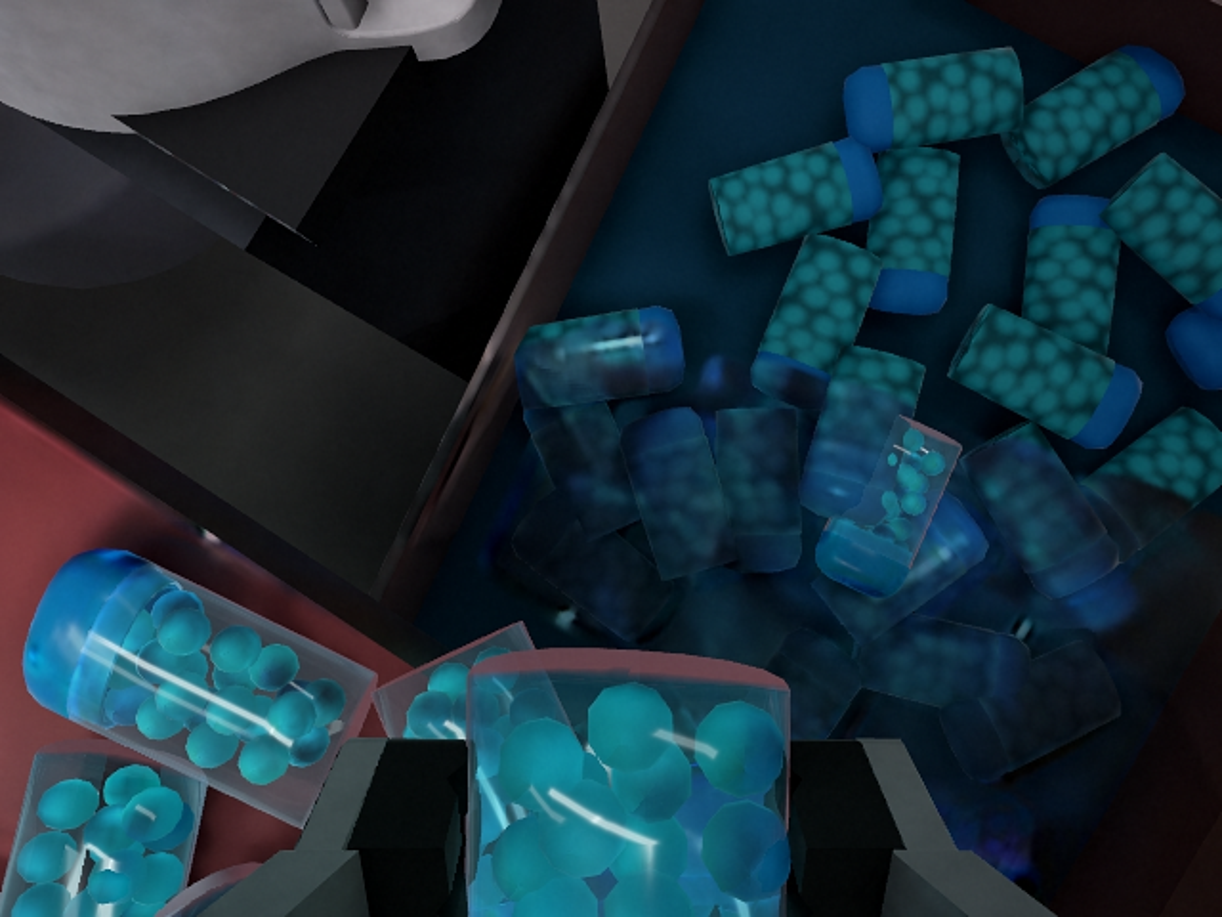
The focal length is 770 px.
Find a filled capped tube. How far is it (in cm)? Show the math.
Position in the image: (256, 728)
Endpoints: (181, 772), (256, 613)
Span in pixels = sqrt((256 - 181)^2 + (772 - 613)^2) = 176 px
Real span ≈ 3.4 cm
Distance from the camera = focal length * real span / span in pixels = 770 * 3.4 / 176 = 14.9 cm
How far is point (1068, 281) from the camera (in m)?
0.321
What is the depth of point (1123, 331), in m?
0.341
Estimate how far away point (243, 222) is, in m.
0.180
